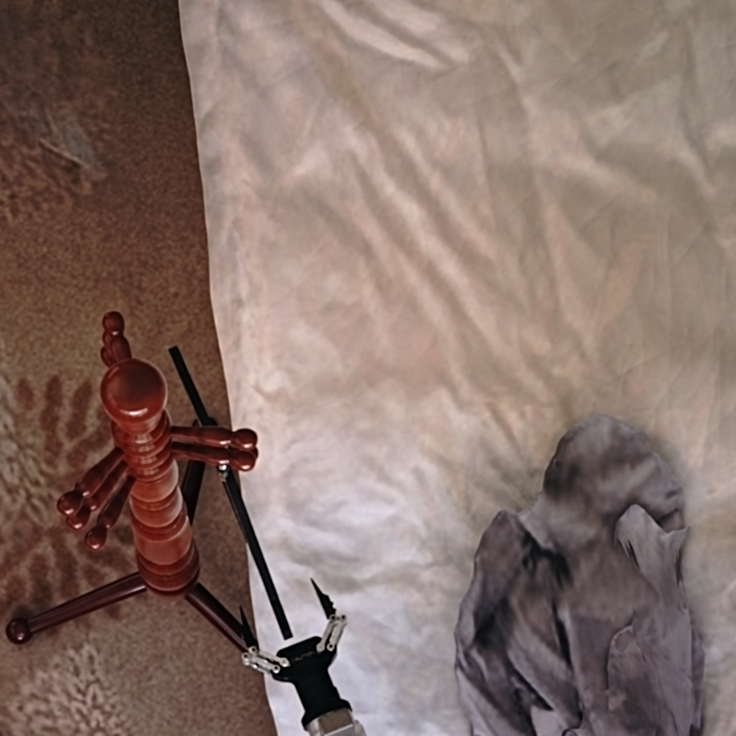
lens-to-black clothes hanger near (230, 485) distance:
3.88 m.
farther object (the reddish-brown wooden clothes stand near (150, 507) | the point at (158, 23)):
The point at (158, 23).
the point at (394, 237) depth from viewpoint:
4.67 m.
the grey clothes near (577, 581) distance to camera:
4.45 m.
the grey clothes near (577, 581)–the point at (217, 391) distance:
1.00 m.
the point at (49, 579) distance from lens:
5.11 m.
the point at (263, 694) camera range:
5.08 m.
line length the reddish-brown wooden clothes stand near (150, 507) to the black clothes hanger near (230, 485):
0.23 m.
